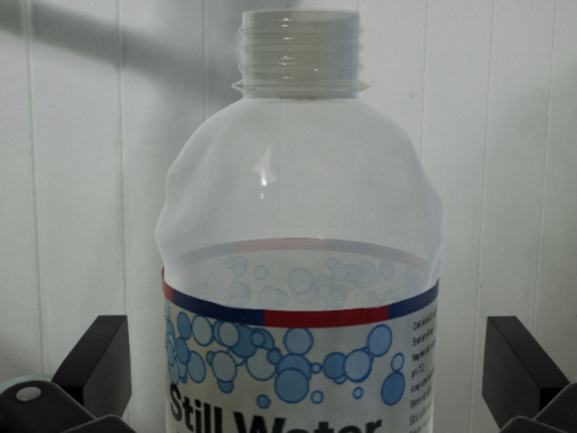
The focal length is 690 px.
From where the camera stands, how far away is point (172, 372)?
0.485 ft

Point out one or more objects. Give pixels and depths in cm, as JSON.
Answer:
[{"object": "clear water bottle", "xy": [315, 335], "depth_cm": 13.0}]

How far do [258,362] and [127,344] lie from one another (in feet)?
0.152

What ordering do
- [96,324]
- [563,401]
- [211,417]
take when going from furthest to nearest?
[96,324], [211,417], [563,401]

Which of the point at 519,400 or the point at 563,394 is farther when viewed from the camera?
the point at 519,400

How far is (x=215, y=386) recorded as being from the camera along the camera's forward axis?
137 mm

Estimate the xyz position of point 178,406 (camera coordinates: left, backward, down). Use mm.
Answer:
(24, -147, 40)

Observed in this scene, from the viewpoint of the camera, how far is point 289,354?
130mm

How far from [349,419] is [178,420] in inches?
1.49

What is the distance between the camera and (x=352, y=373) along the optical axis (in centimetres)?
13.3

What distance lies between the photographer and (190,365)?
141 millimetres

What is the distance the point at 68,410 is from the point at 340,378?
0.050 metres

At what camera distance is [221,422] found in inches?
5.42

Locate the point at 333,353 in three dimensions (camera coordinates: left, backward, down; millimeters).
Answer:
(-8, -131, 26)

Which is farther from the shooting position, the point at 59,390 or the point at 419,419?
the point at 419,419

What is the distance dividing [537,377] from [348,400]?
3.7 centimetres

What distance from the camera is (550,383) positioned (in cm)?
13.1

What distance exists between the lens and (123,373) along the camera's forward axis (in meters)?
0.160
